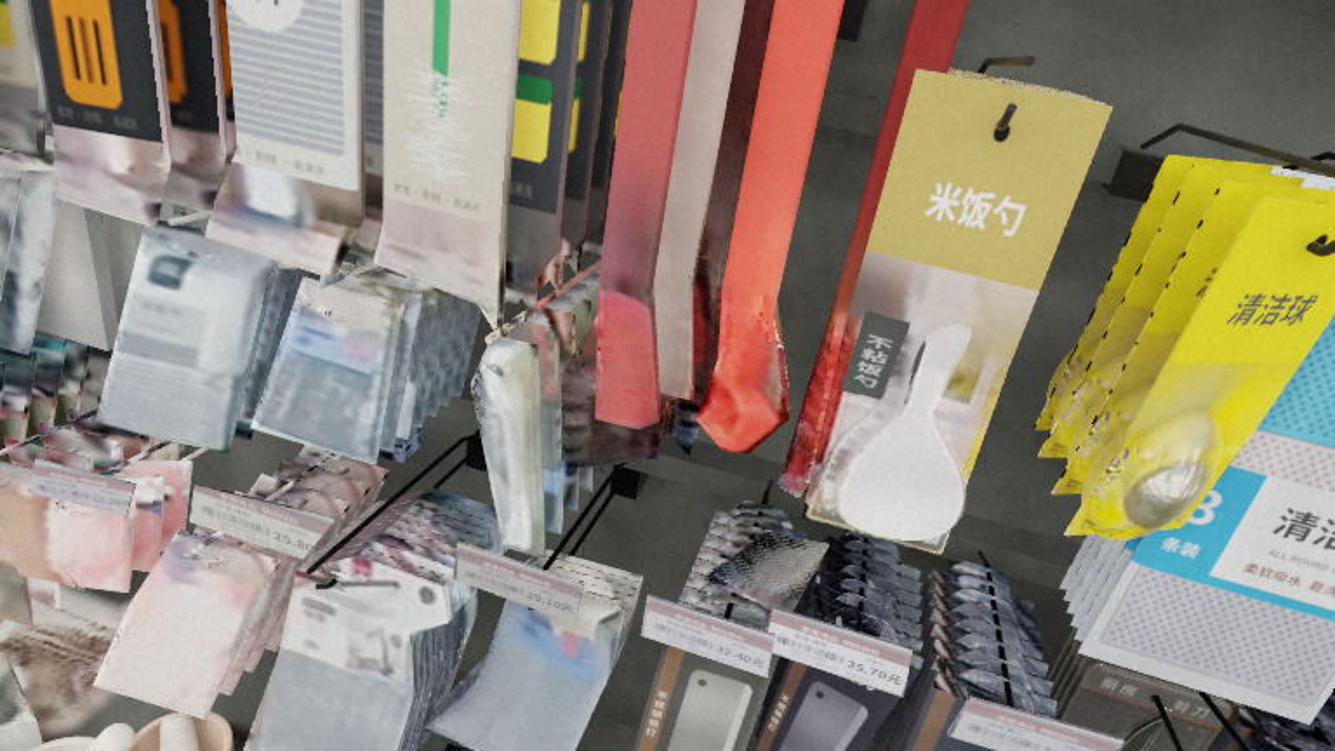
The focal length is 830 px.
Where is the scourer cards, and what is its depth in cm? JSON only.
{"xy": [1195, 279], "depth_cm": 45.1}
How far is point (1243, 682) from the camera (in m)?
0.58
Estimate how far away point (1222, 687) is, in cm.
58.9
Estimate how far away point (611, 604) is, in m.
0.70
